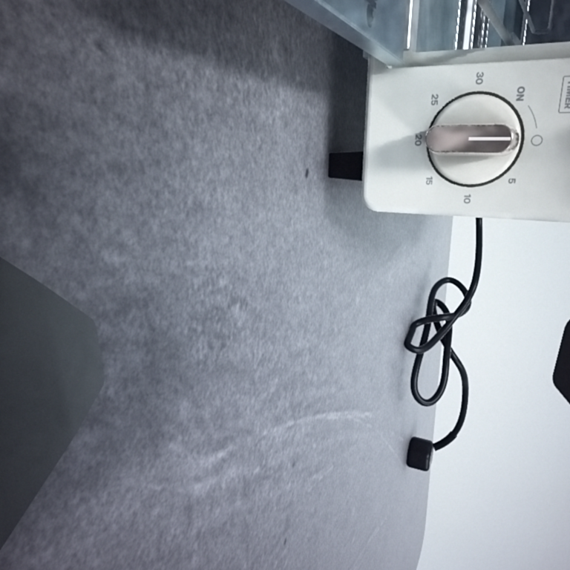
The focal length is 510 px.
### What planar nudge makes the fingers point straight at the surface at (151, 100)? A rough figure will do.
Left by 0.04m; up by 0.03m

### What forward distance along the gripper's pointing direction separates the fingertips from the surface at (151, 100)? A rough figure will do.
0.08m

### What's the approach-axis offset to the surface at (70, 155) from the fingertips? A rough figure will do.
0.05m

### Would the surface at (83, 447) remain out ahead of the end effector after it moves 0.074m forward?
No

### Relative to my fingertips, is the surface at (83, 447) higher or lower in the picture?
Lower

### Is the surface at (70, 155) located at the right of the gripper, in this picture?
No

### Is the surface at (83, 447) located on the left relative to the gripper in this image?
Yes

